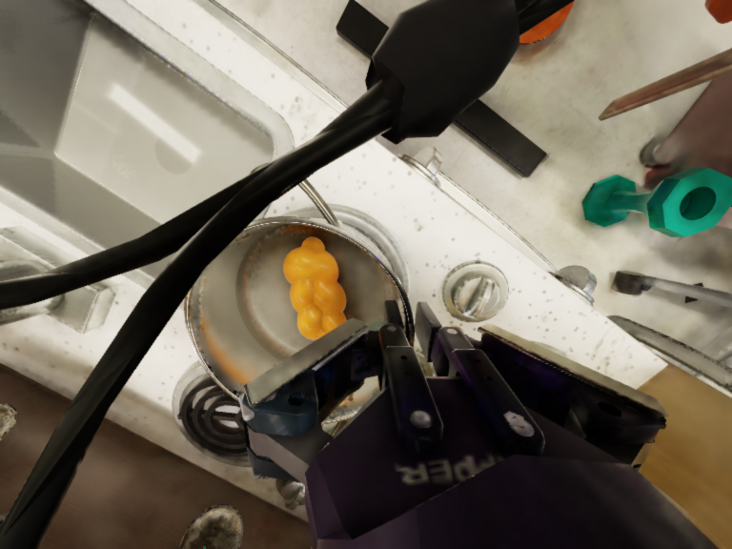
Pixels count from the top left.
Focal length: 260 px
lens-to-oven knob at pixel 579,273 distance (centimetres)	25.4
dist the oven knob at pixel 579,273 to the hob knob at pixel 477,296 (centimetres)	13.8
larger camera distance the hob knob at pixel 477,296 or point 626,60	point 626,60
